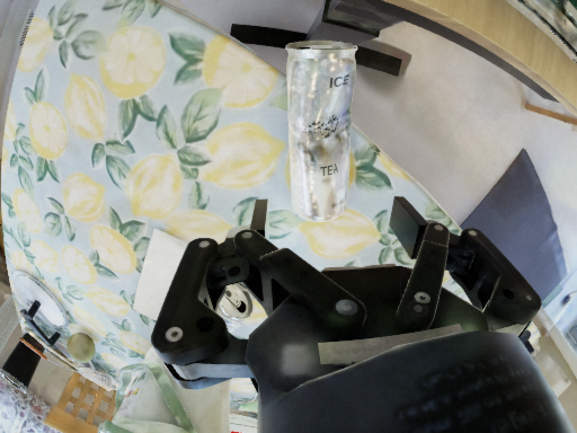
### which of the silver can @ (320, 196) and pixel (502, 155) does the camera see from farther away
pixel (502, 155)

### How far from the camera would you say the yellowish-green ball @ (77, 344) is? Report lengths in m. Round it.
0.37 m

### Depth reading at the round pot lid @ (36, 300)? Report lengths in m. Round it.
0.36 m

